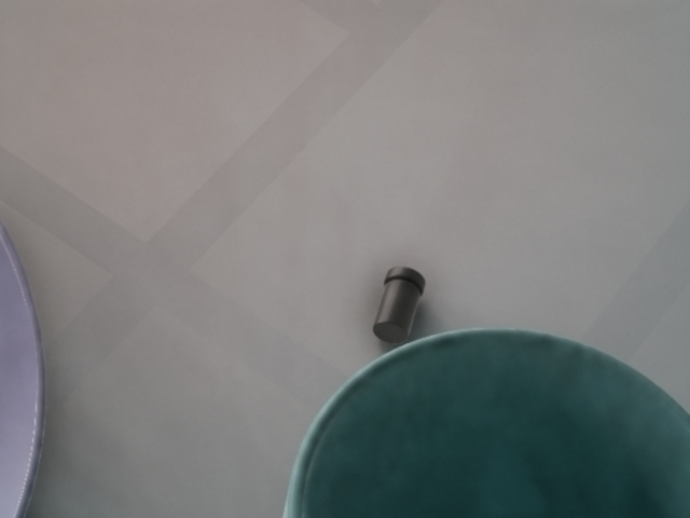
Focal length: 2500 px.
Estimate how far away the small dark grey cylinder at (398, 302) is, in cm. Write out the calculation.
Real size ≈ 1.7 cm
Edges: (389, 342), (408, 267)
Apparent size = sqrt((408 - 389)^2 + (342 - 267)^2) = 77 px
Depth = focal length * real size / apparent size = 2500 * 1.7 / 77 = 55.2 cm
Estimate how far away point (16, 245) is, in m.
0.548
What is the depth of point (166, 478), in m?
0.520
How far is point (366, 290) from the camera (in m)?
0.553
